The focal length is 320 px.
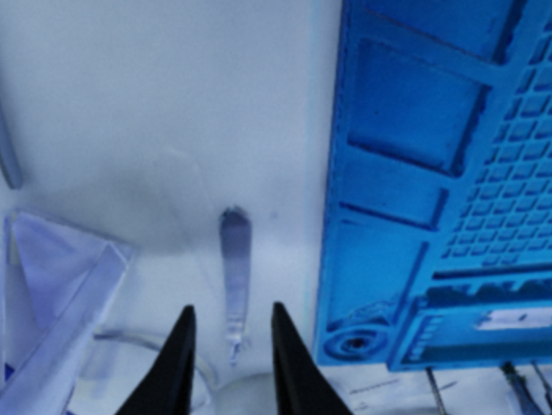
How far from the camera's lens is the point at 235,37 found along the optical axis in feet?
0.298

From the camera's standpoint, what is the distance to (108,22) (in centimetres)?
8.4

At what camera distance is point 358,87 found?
0.102 metres

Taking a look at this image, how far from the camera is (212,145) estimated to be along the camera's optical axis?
109mm

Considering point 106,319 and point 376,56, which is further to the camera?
point 106,319

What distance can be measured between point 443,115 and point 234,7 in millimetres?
70

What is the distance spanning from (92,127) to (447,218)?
0.130m

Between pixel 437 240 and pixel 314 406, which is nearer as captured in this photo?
pixel 314 406

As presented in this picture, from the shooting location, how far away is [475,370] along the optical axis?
23.9 cm

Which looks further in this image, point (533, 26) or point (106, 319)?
point (106, 319)

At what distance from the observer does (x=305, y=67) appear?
0.322 ft

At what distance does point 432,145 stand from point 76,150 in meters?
0.119

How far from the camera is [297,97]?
10.3 centimetres

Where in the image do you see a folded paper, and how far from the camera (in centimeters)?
(55, 264), 13.0 centimeters

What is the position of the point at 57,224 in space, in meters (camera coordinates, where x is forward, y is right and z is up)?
(0.117, -0.089, -0.007)

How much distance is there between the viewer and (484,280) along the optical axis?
15.9cm

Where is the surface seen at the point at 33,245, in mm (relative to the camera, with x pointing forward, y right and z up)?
(122, -104, -16)

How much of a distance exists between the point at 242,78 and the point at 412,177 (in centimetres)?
6.5
